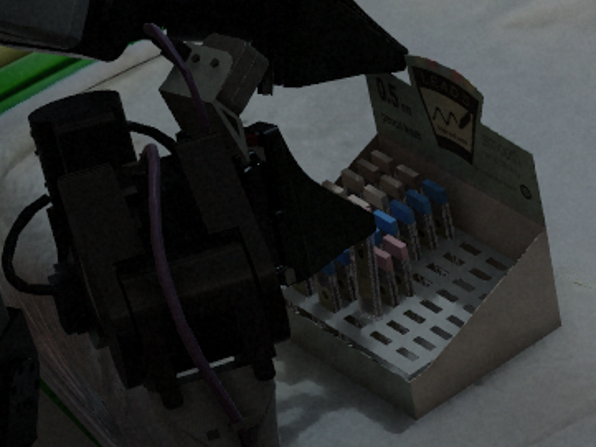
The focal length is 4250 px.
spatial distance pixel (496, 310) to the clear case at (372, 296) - 0.08 m.
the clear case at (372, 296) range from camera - 2.68 m.
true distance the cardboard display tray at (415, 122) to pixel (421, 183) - 0.05 m.
